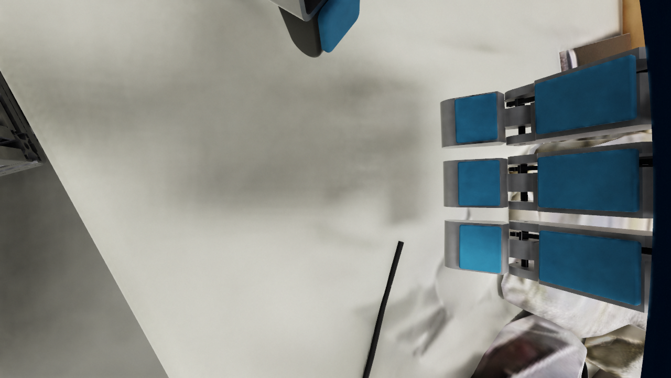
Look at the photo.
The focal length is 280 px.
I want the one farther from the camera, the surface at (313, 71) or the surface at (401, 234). surface at (401, 234)
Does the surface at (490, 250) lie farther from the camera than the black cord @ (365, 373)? No
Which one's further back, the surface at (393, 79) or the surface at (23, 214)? surface at (23, 214)
